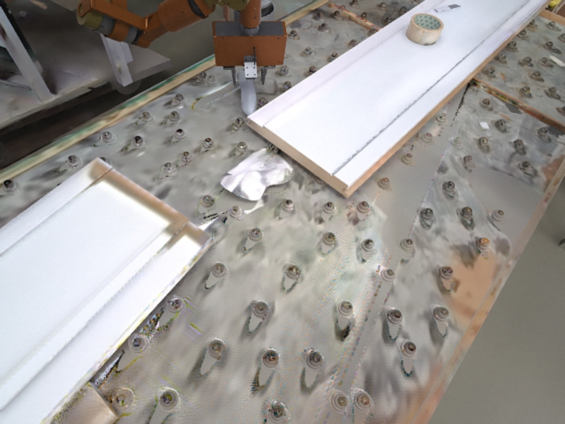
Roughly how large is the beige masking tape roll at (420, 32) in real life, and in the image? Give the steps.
True span: about 9.2 cm
Opposite edges: (409, 22), (438, 36)
Span in the image = sqrt((438 - 409)^2 + (36 - 22)^2) = 32 px
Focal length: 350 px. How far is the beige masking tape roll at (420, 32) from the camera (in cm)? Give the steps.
Depth = focal length * true span / span in the image = 350 * 9.2 / 32 = 100.6 cm
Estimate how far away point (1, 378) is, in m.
0.49
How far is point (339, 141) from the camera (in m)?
0.78
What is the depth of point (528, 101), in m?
1.01
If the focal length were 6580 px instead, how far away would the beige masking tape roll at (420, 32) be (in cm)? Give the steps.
Depth = focal length * true span / span in the image = 6580 * 9.2 / 32 = 1891.7 cm
